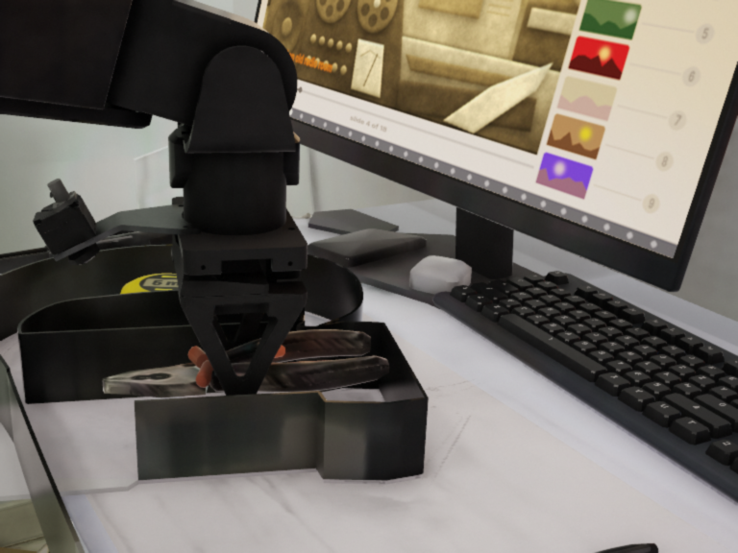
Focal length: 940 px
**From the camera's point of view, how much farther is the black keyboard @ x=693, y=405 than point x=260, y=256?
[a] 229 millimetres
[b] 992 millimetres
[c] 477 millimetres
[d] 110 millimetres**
[d]

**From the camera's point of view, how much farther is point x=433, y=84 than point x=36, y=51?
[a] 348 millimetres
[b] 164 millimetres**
[a]

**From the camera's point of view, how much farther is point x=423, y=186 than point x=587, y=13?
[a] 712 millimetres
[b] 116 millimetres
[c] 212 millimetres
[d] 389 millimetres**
[b]

